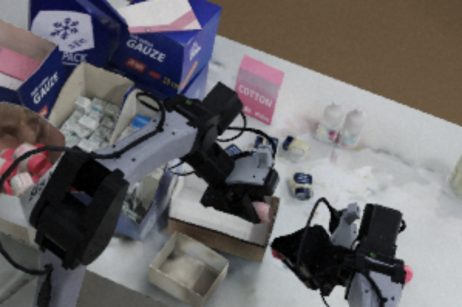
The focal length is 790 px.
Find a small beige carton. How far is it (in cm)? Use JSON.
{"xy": [203, 272], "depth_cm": 140.9}
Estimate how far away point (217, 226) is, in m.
1.47
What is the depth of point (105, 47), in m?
1.41
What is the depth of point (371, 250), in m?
1.12
